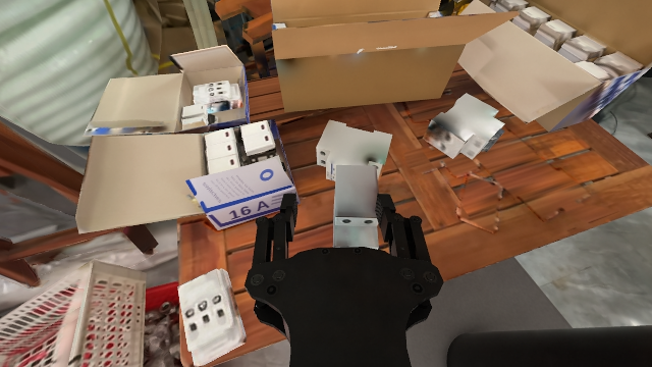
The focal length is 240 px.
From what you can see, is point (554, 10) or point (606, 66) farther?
point (554, 10)

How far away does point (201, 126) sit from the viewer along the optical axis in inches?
13.17

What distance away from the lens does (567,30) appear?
37.9 centimetres

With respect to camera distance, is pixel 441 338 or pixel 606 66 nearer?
pixel 606 66

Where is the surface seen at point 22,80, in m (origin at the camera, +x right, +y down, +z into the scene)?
(-0.589, -0.201, 0.468)

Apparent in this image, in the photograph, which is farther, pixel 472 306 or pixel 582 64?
pixel 472 306

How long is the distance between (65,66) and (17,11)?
0.106m

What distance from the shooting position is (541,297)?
0.536m

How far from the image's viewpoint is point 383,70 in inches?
14.48

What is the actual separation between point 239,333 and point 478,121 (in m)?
0.393

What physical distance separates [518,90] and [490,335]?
15.47 inches

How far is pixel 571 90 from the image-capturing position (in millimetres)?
326

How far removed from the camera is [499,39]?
398mm

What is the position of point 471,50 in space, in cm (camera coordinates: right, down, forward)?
(25.5, -23.4, 42.4)

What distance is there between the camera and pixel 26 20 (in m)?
0.404

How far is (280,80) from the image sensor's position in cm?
35.7
